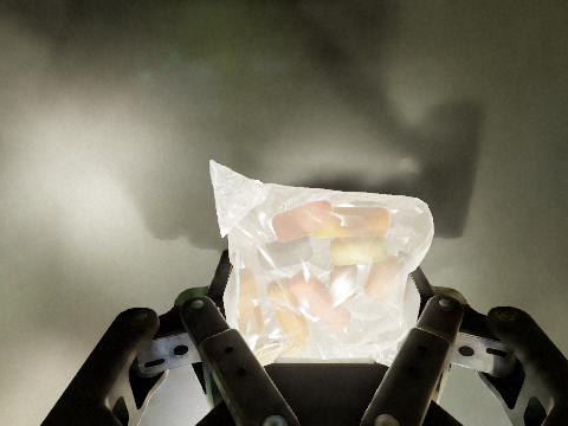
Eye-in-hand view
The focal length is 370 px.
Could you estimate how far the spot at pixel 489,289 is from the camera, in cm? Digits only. 17.9
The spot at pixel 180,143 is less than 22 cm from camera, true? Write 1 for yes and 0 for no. 1
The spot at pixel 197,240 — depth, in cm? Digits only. 17.5
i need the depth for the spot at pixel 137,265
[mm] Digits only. 182
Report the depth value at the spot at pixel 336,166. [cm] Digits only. 15.6
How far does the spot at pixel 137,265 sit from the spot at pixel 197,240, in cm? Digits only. 3.3
